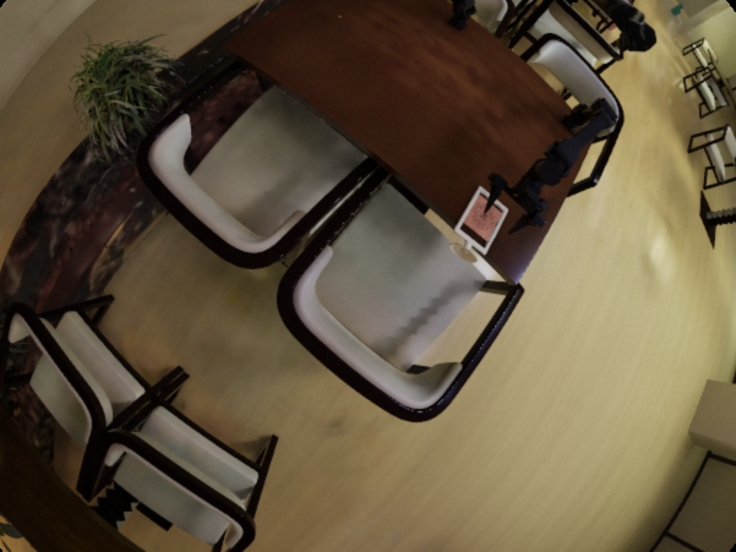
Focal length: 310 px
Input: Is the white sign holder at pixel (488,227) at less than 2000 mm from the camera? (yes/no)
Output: Yes.
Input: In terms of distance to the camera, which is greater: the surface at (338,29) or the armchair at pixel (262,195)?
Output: The armchair at pixel (262,195).
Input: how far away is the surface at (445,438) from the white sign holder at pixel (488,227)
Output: About 1324 mm.
